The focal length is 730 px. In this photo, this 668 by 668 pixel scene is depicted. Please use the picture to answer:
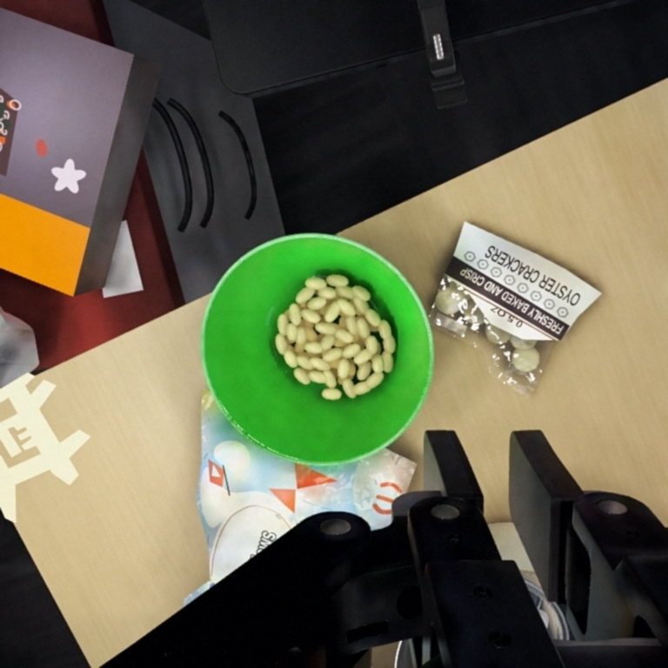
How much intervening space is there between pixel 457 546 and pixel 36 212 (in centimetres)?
70.4

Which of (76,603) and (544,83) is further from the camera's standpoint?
(544,83)

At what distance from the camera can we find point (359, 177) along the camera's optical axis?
1.292 metres

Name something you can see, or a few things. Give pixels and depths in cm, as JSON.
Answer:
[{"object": "peanuts", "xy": [314, 345], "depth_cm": 53.3}]

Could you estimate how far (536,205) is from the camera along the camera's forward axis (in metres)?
0.504

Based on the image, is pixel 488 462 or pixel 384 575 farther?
pixel 488 462

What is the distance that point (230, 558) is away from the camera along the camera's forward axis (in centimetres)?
53.7

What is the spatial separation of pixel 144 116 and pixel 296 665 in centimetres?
71.5

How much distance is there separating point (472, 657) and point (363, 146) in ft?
4.112

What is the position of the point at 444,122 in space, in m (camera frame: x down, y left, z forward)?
(-0.360, -0.189, 1.246)

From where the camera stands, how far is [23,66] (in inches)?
27.40

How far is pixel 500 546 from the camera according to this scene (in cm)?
51.3

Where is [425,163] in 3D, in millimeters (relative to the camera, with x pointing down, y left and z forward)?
(-294, -159, 1266)

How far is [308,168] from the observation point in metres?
1.306

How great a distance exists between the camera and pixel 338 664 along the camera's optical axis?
115mm

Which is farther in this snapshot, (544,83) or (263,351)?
(544,83)

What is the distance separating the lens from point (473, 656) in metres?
0.081

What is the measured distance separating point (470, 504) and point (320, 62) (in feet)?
1.529
